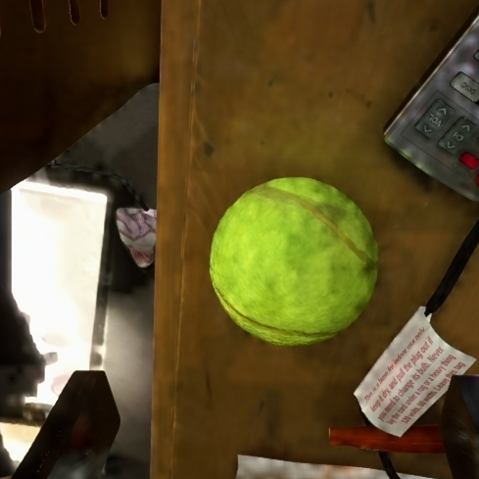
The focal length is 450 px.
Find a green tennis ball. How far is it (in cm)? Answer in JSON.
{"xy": [274, 281], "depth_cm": 13.7}
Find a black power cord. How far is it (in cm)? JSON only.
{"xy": [383, 406], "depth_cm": 22.1}
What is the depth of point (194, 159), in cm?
18.0
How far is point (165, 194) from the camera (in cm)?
19.6
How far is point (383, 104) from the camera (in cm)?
16.7
